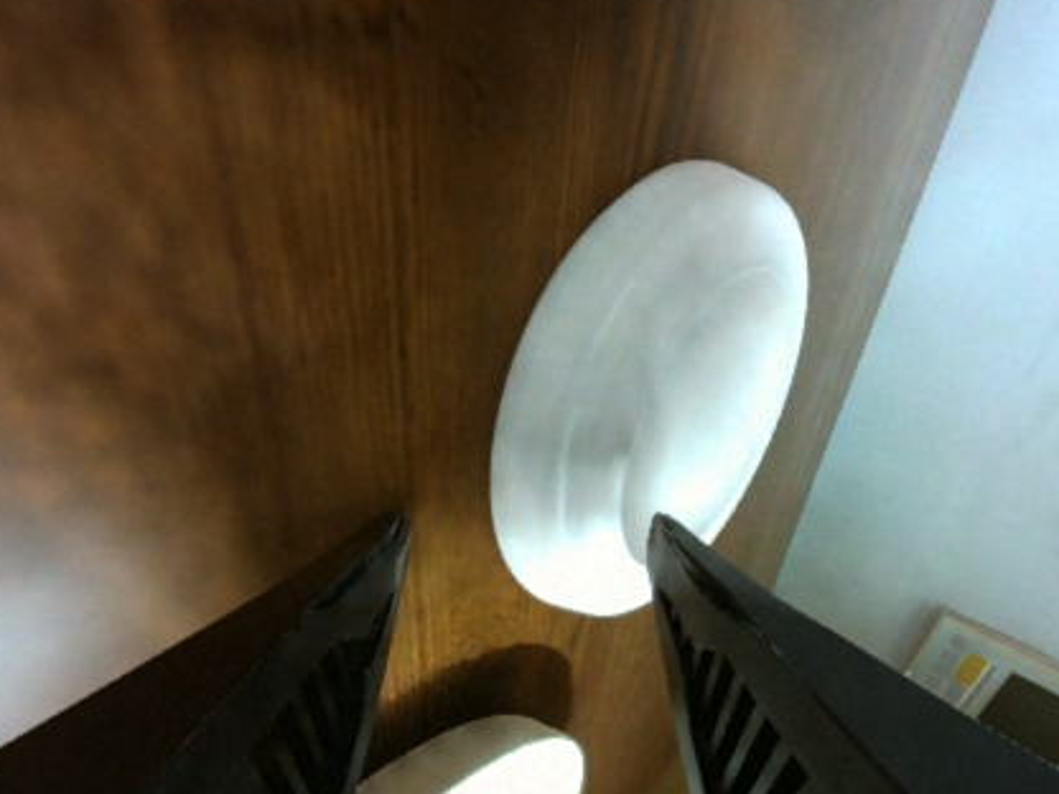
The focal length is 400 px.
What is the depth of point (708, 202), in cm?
11.0
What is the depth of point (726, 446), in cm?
17.5
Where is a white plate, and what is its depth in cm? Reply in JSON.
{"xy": [652, 301], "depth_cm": 10.3}
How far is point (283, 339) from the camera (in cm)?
7.2
